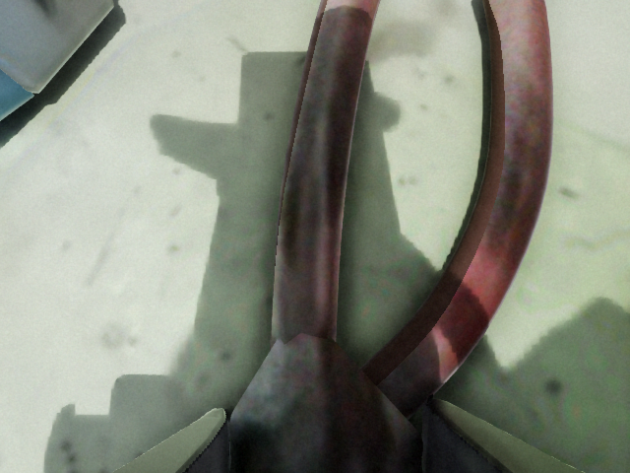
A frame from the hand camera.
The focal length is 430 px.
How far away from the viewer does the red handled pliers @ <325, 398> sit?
73 millimeters
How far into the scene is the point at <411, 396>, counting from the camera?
79 millimeters
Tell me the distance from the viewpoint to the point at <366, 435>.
73 millimeters
